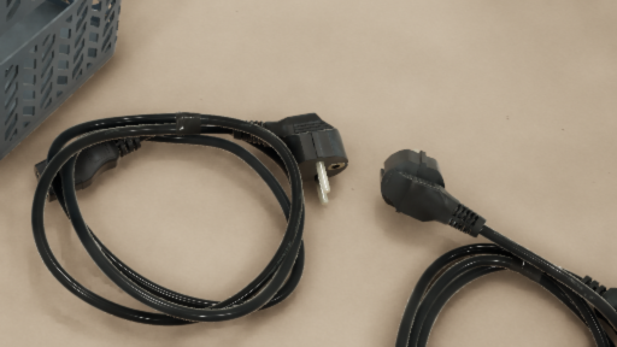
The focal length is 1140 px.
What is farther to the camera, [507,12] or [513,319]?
[507,12]

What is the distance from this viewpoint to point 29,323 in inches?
23.20

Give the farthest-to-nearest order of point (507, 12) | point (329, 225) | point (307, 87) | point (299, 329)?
point (507, 12), point (307, 87), point (329, 225), point (299, 329)

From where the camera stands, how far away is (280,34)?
2.592 ft

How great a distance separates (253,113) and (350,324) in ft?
0.563

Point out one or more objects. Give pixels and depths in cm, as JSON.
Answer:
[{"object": "black coiled cable", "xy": [87, 158], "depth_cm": 65.4}]

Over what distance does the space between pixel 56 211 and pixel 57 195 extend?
0.028 metres

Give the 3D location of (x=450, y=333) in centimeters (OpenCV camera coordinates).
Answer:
(7.8, 8.8, 62.7)

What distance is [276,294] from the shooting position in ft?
2.009

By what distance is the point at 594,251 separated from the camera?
0.688 meters

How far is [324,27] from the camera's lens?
2.636 feet

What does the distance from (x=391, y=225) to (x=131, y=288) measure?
0.570 ft

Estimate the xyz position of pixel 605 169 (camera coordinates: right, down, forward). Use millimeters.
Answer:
(193, -3, 742)

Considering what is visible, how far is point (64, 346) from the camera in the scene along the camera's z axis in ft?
1.912

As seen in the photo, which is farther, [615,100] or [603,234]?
[615,100]

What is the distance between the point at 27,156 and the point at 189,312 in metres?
0.165

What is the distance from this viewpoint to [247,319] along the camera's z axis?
0.612 m

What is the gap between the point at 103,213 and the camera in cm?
65.0
